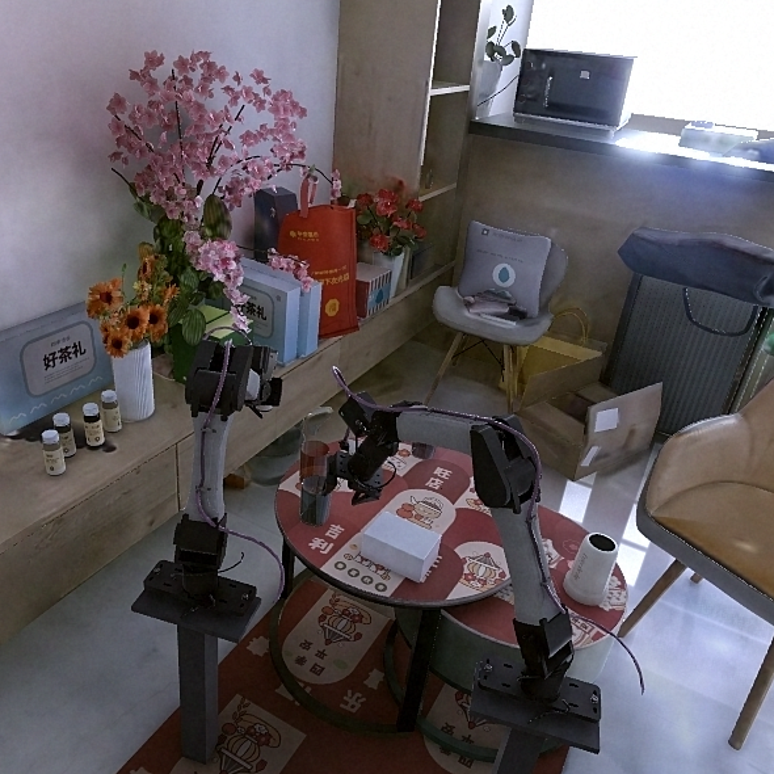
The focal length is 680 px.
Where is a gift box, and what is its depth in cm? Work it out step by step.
Position in the image: (49, 367)
Endpoints: (26, 321), (58, 409)
Apparent span = sqrt((58 - 26)**2 + (409 - 321)**2) = 94 px
Real span ~ 24.4 cm
Depth = focal length * real span / apparent span = 680 * 24.4 / 94 = 176.5 cm
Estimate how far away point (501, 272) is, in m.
2.719
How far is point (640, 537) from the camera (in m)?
2.201
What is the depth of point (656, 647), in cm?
181.2
